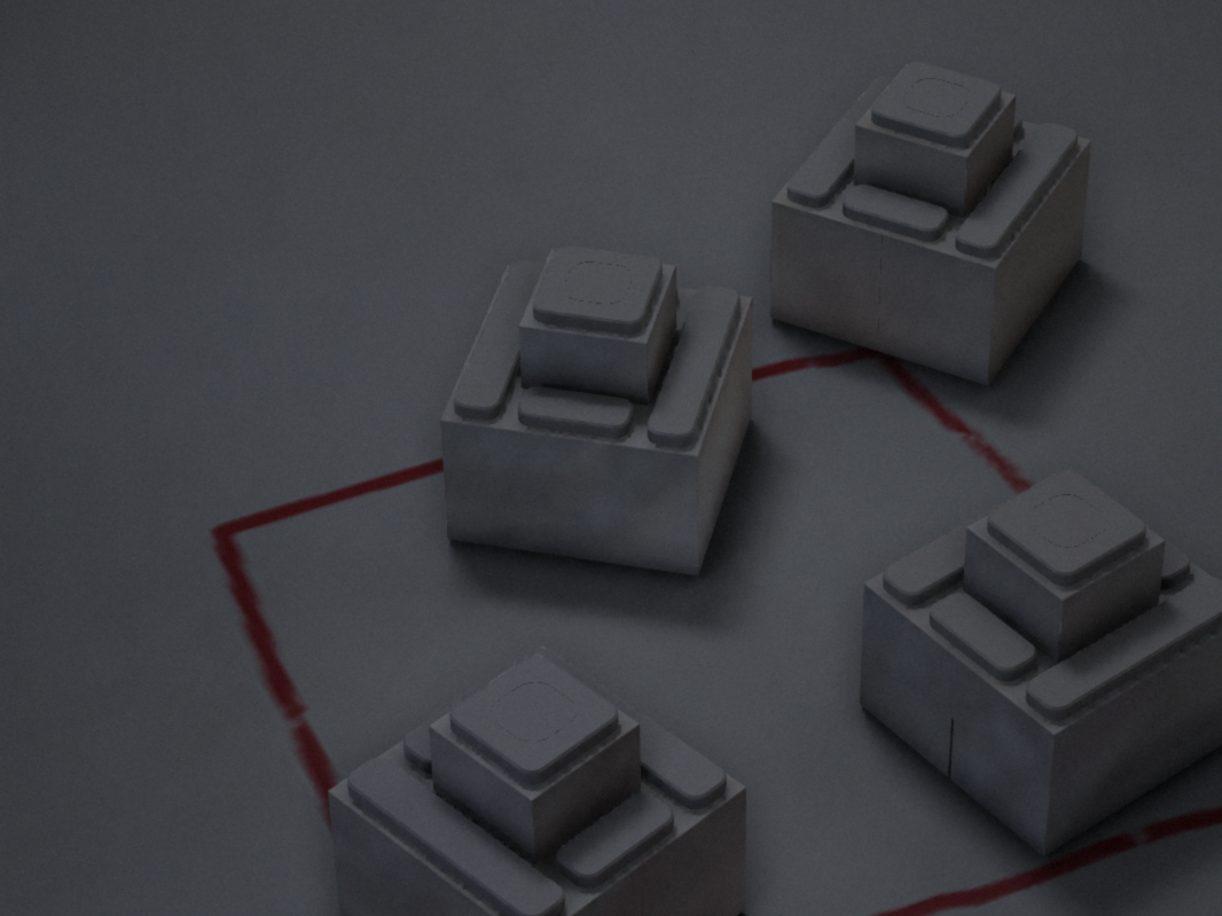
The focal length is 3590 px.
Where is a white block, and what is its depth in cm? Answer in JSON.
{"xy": [1082, 665], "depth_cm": 39.8}
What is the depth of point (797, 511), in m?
0.451
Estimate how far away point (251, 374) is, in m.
0.471
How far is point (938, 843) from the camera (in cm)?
40.7
